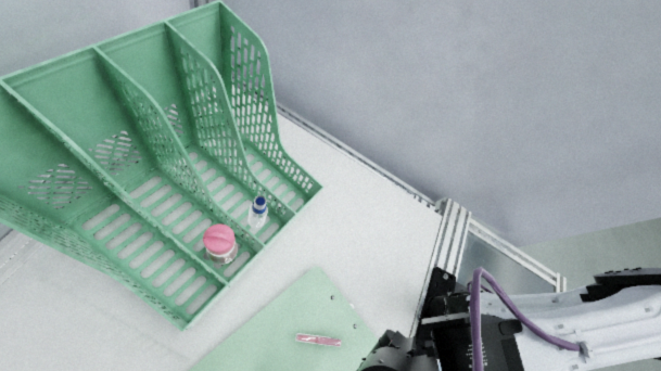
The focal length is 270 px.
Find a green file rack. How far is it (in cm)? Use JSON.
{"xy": [38, 104], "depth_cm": 27.5}
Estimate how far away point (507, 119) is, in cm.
52.8
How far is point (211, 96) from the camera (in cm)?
37.4
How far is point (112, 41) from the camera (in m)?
0.286
